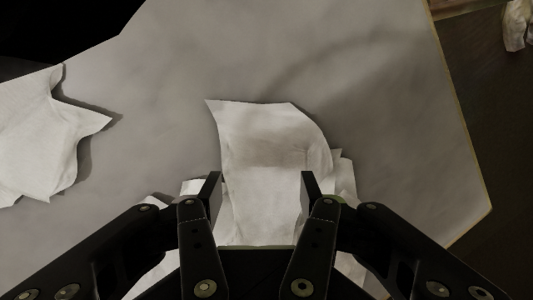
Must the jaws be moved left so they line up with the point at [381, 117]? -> No
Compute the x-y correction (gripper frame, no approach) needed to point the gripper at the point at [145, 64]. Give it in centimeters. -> Left 9.4 cm, up 7.8 cm
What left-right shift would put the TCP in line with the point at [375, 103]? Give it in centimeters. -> Right 12.2 cm
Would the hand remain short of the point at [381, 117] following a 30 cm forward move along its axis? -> No
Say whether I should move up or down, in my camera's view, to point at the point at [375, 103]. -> Up
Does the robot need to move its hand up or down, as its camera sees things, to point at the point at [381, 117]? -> Up
